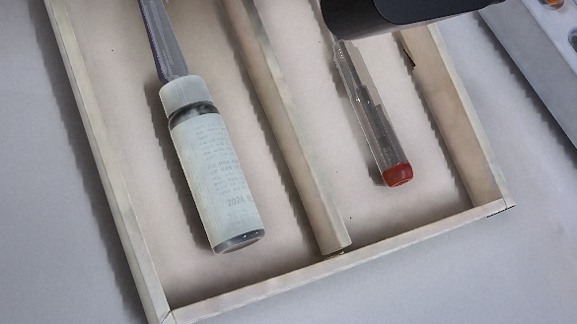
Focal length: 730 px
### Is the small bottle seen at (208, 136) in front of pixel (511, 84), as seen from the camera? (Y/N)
Y.

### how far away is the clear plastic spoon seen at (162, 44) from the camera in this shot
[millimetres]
341 mm.

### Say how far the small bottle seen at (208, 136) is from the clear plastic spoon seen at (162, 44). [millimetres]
59 mm.

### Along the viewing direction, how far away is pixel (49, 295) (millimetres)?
295 mm.

